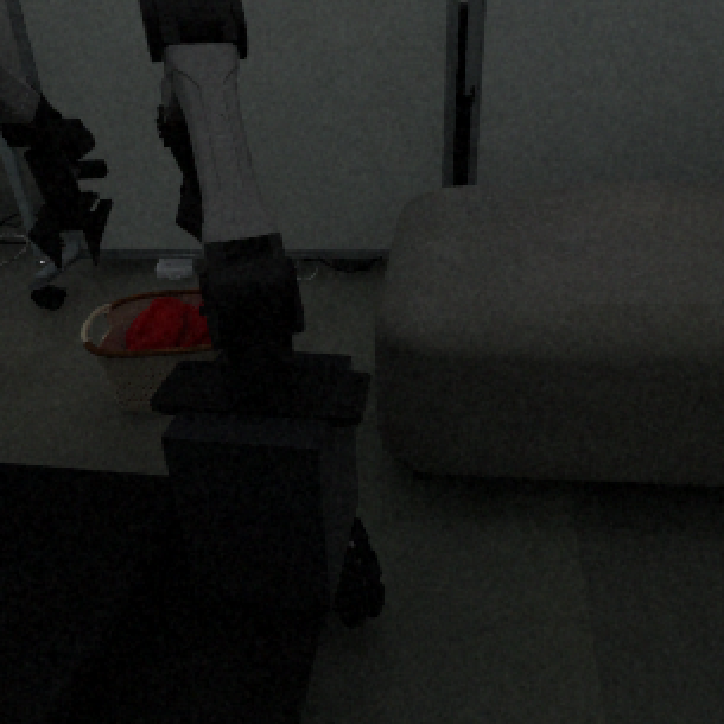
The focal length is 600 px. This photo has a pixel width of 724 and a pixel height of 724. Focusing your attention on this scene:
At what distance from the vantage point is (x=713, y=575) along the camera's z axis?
85.3cm

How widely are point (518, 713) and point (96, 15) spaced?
1503mm

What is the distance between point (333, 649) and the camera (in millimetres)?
829

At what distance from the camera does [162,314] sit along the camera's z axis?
1183 mm

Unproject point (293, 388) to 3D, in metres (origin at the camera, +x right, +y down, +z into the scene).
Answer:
(-0.058, 0.013, 0.606)

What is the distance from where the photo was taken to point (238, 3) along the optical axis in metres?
0.55

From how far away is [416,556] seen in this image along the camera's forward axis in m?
0.92

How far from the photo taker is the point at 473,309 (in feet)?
2.57

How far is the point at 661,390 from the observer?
768mm

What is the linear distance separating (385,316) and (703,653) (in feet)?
1.90

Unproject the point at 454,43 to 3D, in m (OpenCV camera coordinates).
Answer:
(0.220, -0.742, 1.249)

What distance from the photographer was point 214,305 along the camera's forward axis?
21.50 inches

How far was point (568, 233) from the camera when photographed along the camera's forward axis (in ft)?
2.92

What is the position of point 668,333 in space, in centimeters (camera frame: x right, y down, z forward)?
(40.1, -4.5, 73.3)
